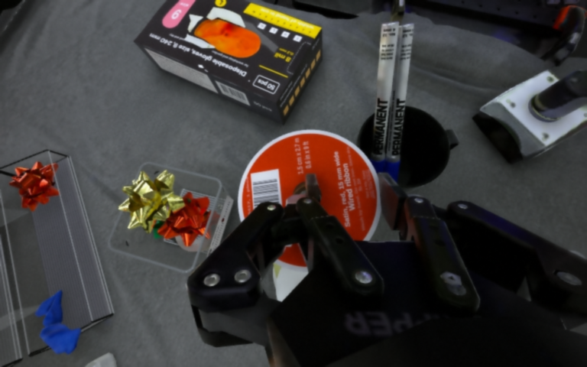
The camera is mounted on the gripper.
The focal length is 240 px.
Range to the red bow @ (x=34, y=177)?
332 millimetres.
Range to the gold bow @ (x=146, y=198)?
238 millimetres.
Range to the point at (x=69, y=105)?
397 millimetres.
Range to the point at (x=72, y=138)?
380 millimetres.
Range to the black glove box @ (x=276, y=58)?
317 millimetres.
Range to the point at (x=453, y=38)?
349 millimetres.
